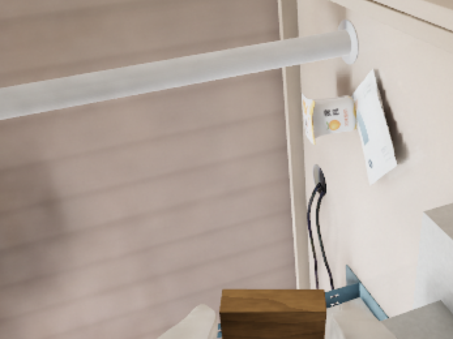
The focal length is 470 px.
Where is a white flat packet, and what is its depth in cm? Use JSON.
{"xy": [384, 159], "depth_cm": 55.1}
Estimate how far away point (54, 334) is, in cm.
91.5
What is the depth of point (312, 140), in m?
0.618
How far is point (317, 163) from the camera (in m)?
0.834
